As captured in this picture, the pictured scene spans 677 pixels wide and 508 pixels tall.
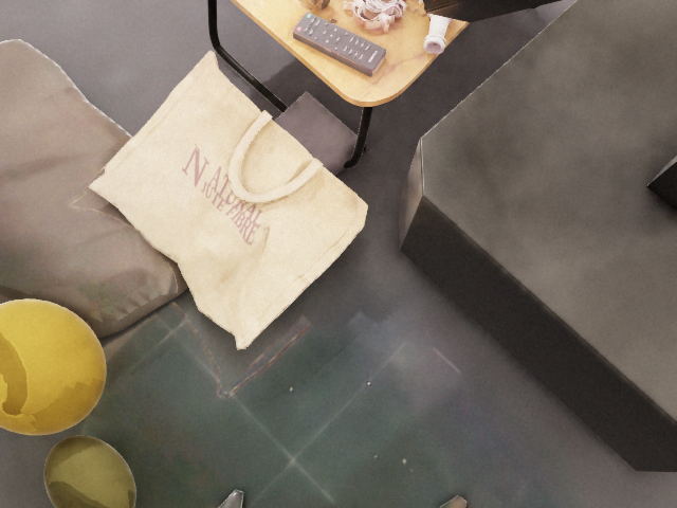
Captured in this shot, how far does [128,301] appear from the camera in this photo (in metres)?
0.843

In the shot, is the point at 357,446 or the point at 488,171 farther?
the point at 357,446

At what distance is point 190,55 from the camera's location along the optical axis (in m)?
1.101

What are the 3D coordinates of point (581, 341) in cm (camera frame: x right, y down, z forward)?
(29.9, 10.8, 69.7)

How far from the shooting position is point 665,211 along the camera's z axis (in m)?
0.754

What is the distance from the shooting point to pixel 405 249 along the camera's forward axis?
0.920 metres

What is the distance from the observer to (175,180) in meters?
0.853

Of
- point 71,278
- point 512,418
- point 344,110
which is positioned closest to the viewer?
point 71,278

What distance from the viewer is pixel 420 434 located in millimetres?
873

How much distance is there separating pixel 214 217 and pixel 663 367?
0.646 metres

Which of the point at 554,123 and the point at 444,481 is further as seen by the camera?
the point at 444,481

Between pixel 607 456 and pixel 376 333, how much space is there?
1.319 ft

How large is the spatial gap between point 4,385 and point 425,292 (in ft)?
2.041

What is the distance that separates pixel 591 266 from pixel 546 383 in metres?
0.232

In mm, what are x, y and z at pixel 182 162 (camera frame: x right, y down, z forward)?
(-236, -139, 856)

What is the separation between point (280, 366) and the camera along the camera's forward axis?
900 mm

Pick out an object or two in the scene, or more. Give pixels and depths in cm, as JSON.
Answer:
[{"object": "dark remote control", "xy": [348, 54], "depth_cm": 80.5}, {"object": "plastic pipe fitting", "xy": [441, 22], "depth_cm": 81.5}, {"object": "beige bag", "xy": [203, 182], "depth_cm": 87.0}]

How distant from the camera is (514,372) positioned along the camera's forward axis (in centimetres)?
91.3
